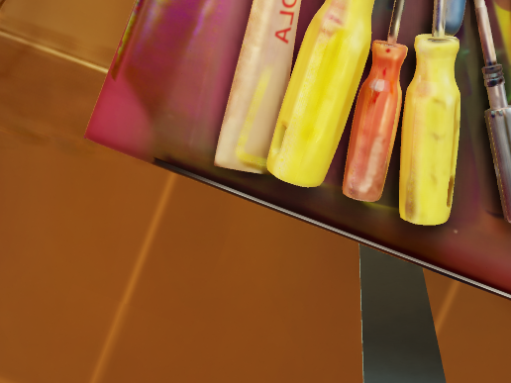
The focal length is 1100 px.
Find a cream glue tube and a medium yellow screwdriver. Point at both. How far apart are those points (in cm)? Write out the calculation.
Cream glue tube: at (258, 102), depth ≈ 53.8 cm
Medium yellow screwdriver: at (427, 200), depth ≈ 53.3 cm
Offset in the image plane ≈ 9.5 cm
Depth offset = 53.8 - 53.3 = 0.5 cm
Distance = sqrt(offset in the image plane^2 + depth offset^2) = sqrt(9.5^2 + 0.5^2) = 9.5 cm
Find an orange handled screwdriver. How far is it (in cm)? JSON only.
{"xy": [365, 178], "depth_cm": 53.4}
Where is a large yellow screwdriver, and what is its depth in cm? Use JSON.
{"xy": [300, 127], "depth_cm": 52.3}
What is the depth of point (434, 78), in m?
0.53
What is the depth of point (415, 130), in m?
0.53
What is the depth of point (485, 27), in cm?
53.6
